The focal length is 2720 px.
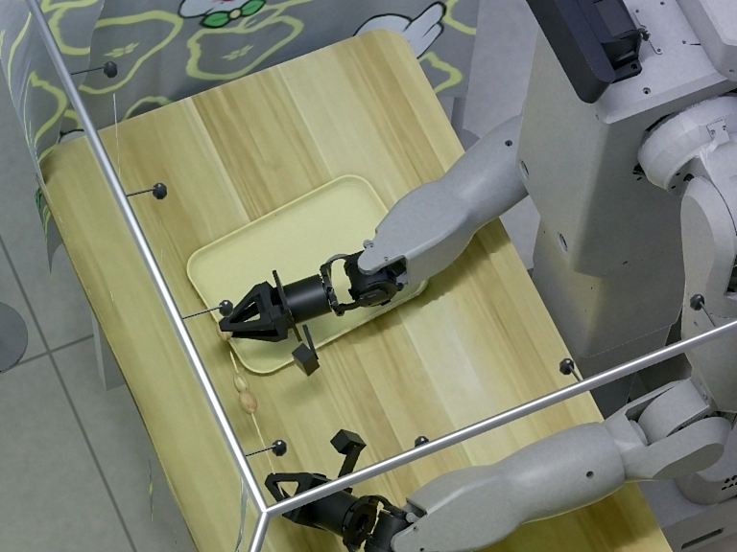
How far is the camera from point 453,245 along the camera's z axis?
3797mm

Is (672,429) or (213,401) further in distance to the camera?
(672,429)

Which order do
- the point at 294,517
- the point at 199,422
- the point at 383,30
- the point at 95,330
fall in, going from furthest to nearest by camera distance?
1. the point at 95,330
2. the point at 383,30
3. the point at 199,422
4. the point at 294,517

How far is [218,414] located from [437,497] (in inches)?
36.47

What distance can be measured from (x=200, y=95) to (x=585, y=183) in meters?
0.837

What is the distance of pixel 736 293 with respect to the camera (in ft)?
11.115

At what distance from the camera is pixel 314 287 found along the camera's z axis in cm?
376.0

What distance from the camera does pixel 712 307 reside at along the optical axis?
3415 millimetres

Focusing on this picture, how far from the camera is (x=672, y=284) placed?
3836 millimetres

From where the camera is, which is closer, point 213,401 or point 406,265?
point 213,401

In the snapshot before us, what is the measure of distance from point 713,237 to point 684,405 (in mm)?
386

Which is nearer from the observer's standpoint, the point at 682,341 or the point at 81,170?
the point at 682,341

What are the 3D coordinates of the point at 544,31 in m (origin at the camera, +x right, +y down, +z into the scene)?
(0.210, -0.293, 3.243)

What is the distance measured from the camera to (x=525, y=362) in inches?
153.05

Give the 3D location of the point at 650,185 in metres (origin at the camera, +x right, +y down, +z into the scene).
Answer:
(0.362, -0.116, 3.490)

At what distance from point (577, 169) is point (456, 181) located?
15.31 inches

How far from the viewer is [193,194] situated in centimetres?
398.6

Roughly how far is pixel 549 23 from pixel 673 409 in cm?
64.5

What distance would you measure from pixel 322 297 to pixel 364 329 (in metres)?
0.161

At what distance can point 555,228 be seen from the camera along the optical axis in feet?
11.908

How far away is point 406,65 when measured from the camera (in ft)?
13.432

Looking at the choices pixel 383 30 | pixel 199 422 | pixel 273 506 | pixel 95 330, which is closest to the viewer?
pixel 273 506

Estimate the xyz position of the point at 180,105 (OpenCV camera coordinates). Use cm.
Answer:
(-28.0, -25.4, 405.0)
